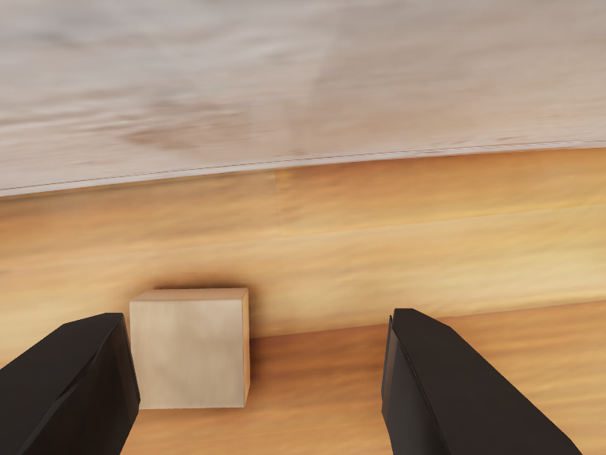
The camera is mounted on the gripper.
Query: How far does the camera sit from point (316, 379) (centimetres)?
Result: Maybe 11.4 cm.
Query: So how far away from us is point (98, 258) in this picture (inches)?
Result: I'd say 4.3 in.
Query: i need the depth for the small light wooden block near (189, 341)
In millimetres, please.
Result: I'd say 98 mm.
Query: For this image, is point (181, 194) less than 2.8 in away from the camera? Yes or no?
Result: No.
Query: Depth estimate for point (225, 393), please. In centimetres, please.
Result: About 9.8 cm from the camera.
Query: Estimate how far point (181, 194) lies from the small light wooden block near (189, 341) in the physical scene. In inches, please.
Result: The distance is about 1.7 in.
